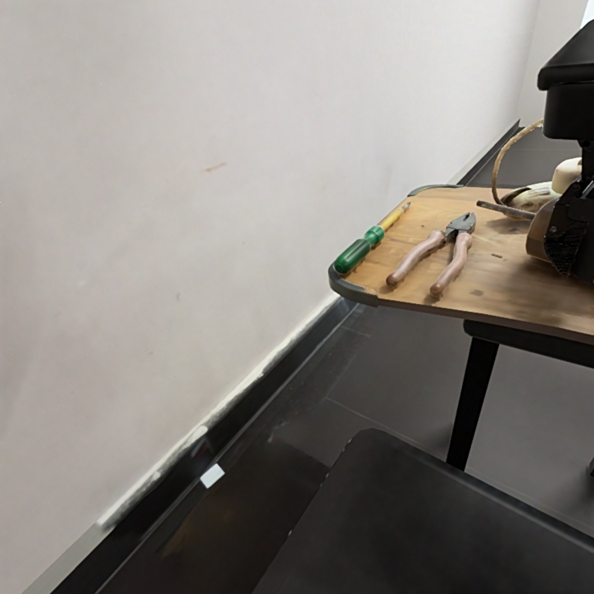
the cream white cable @ (x=495, y=170) depth from viewpoint:
41 cm.
3D dist the pink handled pliers @ (x=455, y=227) to the green handled screwdriver @ (x=346, y=256):
16 cm.
more distant of the spot at (x=34, y=537) / the pink handled pliers @ (x=455, y=227):
The spot at (x=34, y=537).
the green handled screwdriver @ (x=346, y=256) camera range:
40 cm.
which farther the spot at (x=553, y=131) or the spot at (x=294, y=306):
The spot at (x=294, y=306).
true distance the cream white cable @ (x=495, y=170) to the spot at (x=294, y=306):
61 cm.
